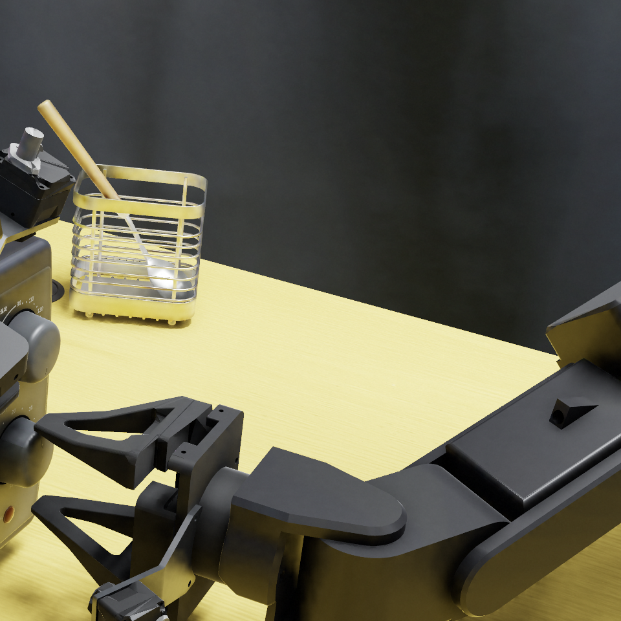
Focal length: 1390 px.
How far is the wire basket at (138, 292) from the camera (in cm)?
113.8
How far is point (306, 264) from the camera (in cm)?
166.3
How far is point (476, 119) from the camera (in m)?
1.551
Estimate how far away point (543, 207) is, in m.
1.578
